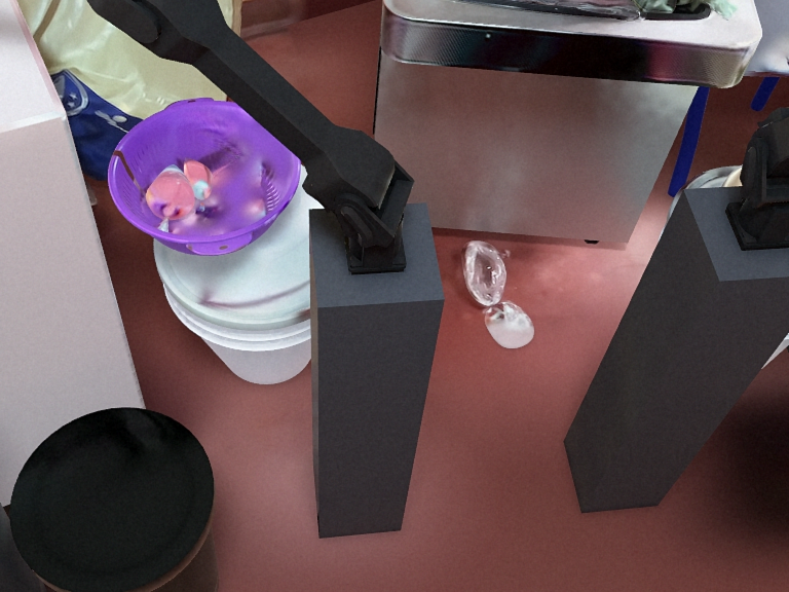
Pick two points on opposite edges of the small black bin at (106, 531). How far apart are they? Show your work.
Real size ≈ 26.2 cm
Opposite edges: (10, 499), (215, 499)
Apparent size = 215 - 10 = 205 px
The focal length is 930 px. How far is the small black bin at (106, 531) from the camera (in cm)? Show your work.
Depth = focal length * real size / apparent size = 930 * 26.2 / 205 = 118.9 cm
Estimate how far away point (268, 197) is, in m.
1.429
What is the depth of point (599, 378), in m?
1.497
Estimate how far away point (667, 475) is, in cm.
154.0
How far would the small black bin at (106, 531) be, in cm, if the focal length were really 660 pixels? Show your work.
Depth = focal length * real size / apparent size = 660 * 26.2 / 205 = 84.4 cm
